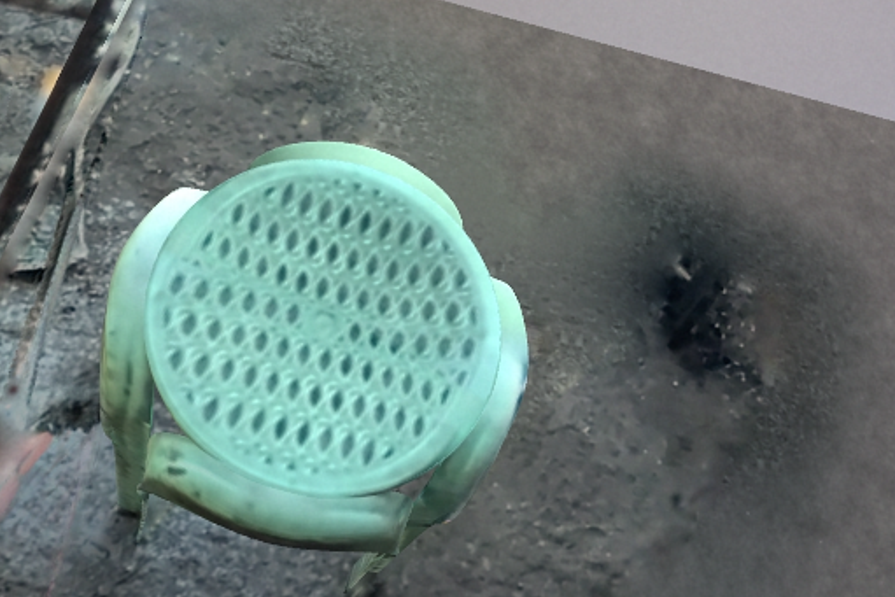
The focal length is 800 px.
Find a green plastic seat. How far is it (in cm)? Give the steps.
Position in the image: (295, 310)
Edges: (105, 308), (518, 410)
Span in pixels = sqrt((518 - 105)^2 + (410 - 308)^2) = 425 px
Real span ≈ 31.7 cm
Depth = focal length * real span / span in pixels = 800 * 31.7 / 425 = 59.7 cm
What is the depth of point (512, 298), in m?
0.65
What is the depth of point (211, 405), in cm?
55.5
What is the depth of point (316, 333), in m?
0.60
